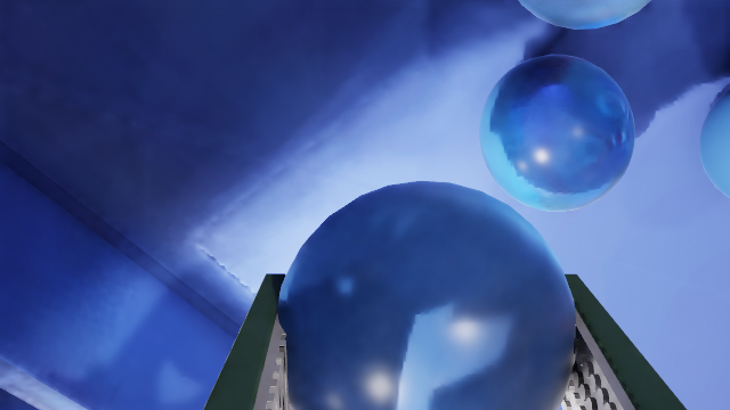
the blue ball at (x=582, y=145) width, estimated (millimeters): 62
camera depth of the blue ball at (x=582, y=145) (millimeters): 250
